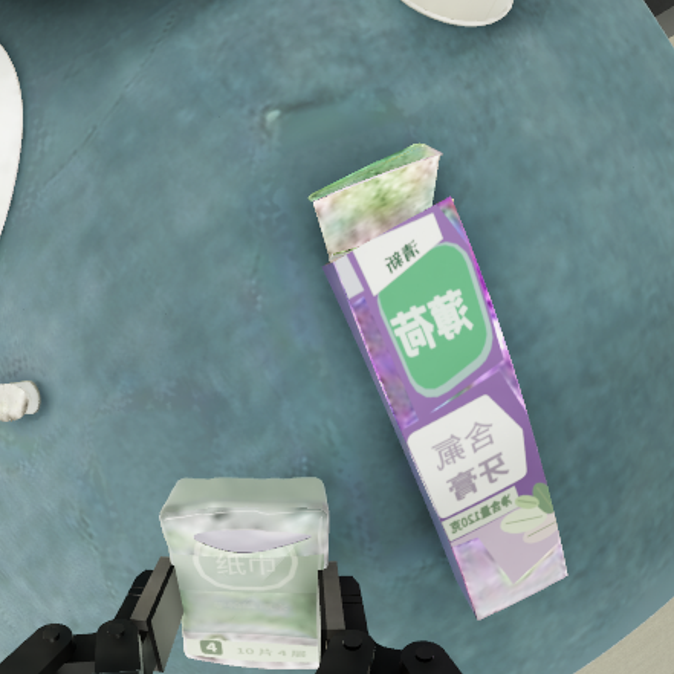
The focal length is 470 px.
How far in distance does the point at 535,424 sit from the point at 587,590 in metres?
0.14

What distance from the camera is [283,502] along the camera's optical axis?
0.14m

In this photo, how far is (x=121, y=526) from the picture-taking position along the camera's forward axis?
21.5 cm

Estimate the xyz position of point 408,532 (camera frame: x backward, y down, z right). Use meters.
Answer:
(-0.229, 0.101, 0.039)

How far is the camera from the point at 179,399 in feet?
0.69

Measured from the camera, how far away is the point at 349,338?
213mm

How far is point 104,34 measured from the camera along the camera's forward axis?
0.18m

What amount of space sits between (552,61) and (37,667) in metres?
0.32

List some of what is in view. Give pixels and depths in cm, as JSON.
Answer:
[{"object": "purple toothpaste box", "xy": [466, 396], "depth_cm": 18.0}, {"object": "toothbrush", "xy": [5, 399], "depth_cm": 18.6}]

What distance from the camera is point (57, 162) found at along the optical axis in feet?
0.62

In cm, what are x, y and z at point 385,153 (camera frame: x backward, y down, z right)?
(-20.3, -8.4, 2.3)

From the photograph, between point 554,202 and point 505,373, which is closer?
point 505,373

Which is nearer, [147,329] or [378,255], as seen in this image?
[378,255]

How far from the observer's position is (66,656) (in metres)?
0.09

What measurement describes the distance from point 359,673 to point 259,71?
0.23 m

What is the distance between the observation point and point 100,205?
0.20 m

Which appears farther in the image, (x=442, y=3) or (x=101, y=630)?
(x=442, y=3)

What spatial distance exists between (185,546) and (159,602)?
0.85 inches
